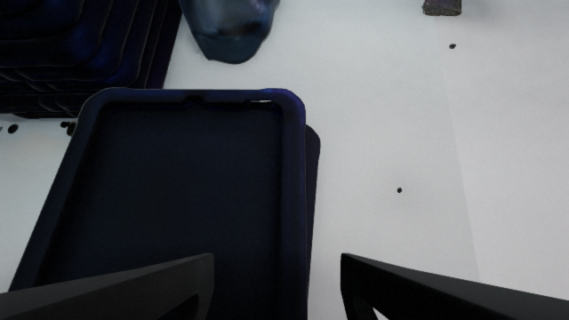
offset from gripper axis to the point at (92, 122)	left by 12 centimeters; up by 6 centimeters
the point at (140, 9) side-to-side offset relative to the gripper	left by 13 centimeters
hand lateral shift for the point at (170, 236)	left by 6 centimeters
the point at (92, 122) offset from the fingertips along pointing direction	6 centimeters
forward fingertip travel left to the point at (170, 236)	4 centimeters
